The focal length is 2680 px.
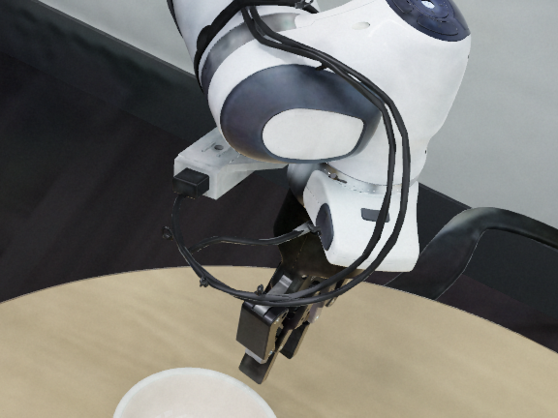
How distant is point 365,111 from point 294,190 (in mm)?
123

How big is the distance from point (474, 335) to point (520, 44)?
0.777m

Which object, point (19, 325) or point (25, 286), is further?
point (25, 286)

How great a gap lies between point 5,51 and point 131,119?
0.587 ft

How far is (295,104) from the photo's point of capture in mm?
1776

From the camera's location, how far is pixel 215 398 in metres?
2.062

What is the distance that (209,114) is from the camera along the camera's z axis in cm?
319.9

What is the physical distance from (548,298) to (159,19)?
56.3 cm

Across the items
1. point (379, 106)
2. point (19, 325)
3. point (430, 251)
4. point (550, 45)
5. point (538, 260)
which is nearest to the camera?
point (379, 106)

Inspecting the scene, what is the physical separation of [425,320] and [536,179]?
34.33 inches

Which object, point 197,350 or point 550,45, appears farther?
point 550,45

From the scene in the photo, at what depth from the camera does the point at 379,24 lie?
5.884 feet

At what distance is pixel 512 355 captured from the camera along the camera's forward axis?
2.195 metres

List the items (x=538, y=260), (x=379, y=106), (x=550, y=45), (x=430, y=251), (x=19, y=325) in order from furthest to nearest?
1. (x=538, y=260)
2. (x=550, y=45)
3. (x=430, y=251)
4. (x=19, y=325)
5. (x=379, y=106)

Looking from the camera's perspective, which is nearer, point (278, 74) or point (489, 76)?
point (278, 74)

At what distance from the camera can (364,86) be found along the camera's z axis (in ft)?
5.902

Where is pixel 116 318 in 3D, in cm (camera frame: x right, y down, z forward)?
(-13.0, 8.8, 214.3)

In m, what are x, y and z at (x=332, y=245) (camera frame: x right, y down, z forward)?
(0.037, 0.025, 1.852)

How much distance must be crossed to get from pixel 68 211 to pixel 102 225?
0.044m

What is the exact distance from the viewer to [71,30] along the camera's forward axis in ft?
10.511

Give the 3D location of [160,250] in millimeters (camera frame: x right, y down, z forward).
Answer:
(-139, 48, 3136)

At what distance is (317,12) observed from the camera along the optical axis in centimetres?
182.9

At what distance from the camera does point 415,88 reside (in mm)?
1812
